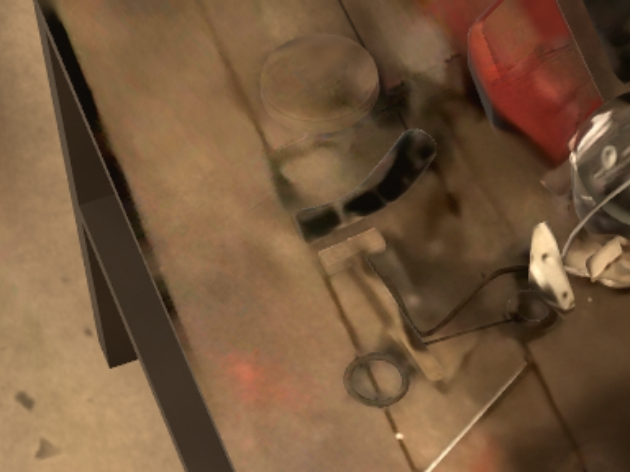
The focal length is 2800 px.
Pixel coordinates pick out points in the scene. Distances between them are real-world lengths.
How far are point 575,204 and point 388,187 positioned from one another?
18.5 cm

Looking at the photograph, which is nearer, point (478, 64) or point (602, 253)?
point (602, 253)

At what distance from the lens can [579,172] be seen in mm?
2720

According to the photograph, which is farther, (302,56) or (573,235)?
(302,56)

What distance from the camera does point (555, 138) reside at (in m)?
2.75

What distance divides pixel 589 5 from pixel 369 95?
0.25 metres

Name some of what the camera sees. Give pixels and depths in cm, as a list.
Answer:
- round beige cover (315, 90): 283.4 cm
- black curved strip (342, 215): 274.2 cm
- dark ring (348, 371): 265.1 cm
- wooden hammer (335, 259): 272.0 cm

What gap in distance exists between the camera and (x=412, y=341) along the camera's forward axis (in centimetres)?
265.8

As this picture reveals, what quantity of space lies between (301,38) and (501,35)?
0.694ft

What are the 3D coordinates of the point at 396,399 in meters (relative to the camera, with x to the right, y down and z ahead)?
(0.076, 0.153, 2.629)

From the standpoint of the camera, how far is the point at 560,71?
2.80 meters

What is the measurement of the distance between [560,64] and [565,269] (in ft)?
0.74

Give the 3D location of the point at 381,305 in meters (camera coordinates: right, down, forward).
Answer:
(0.064, 0.067, 2.691)

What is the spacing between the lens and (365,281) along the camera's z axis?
2.71 meters

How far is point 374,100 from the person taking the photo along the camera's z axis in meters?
2.86

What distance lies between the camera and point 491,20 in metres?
2.85

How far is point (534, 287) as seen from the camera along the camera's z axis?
263.7 centimetres
